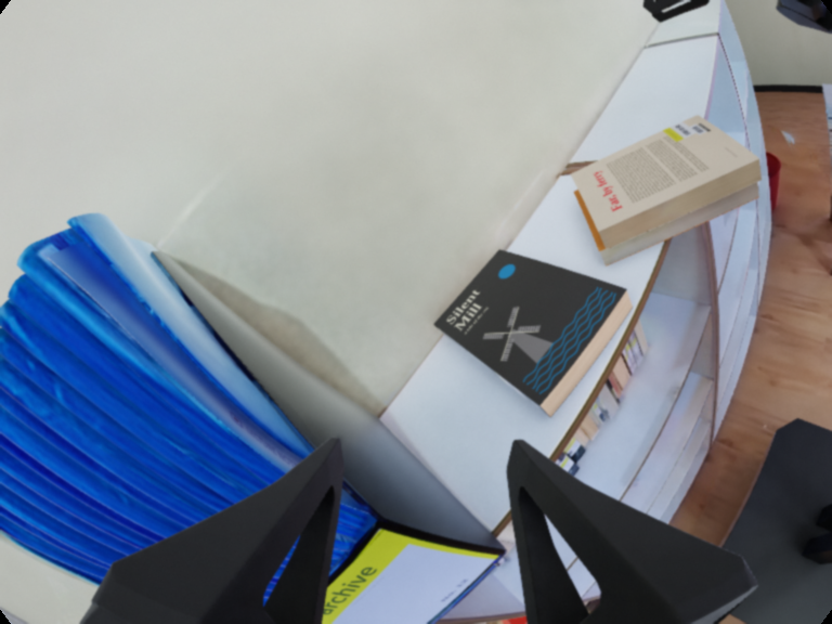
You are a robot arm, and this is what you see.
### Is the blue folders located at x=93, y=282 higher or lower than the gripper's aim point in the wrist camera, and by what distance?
Up: 0.055 meters

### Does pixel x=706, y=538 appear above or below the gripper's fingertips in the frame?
Below

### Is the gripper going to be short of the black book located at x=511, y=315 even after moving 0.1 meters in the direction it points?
Yes

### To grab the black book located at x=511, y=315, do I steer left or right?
Right

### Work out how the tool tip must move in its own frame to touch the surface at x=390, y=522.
Left: 0.017 meters / down: 0.085 meters / forward: 0.033 meters

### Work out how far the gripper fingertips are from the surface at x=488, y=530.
About 0.220 meters

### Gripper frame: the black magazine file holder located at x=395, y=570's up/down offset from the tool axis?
Down: 0.132 meters

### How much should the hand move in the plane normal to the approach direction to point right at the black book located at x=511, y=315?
Right: 0.099 meters / down: 0.059 meters

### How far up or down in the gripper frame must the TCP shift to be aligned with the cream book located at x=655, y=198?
Up: 0.082 meters

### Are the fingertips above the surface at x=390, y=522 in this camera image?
Yes

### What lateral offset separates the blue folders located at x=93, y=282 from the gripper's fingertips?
Left: 0.121 meters

